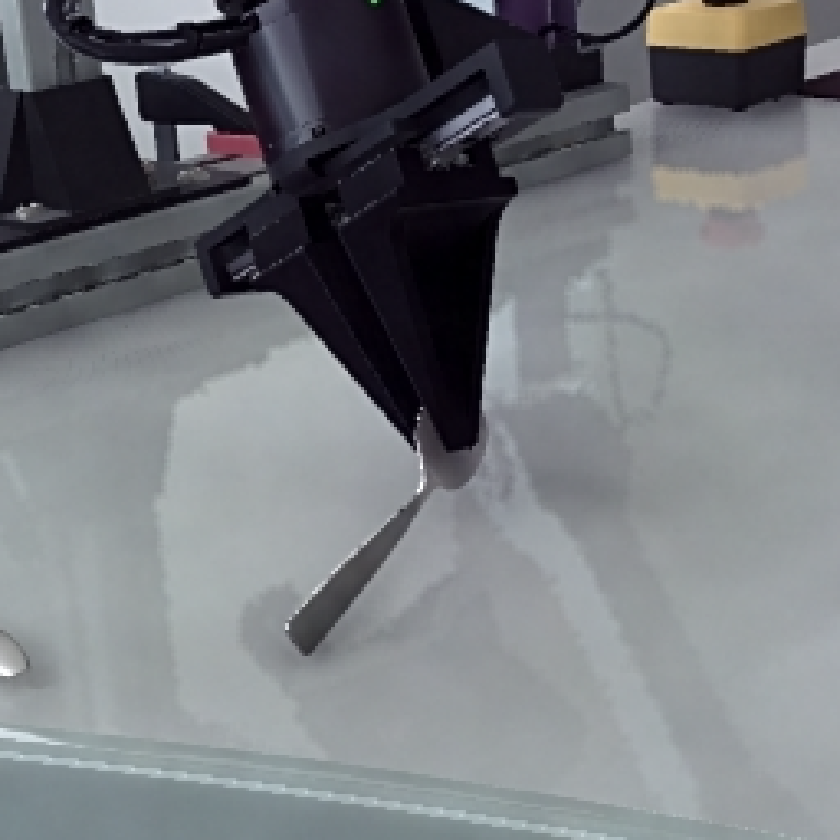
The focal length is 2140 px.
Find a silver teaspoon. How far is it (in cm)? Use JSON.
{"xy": [306, 618], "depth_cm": 57.7}
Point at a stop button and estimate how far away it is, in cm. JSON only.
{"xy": [710, 60], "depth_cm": 125.4}
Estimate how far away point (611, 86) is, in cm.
114.4
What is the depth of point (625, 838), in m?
0.36
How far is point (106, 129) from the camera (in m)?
0.92
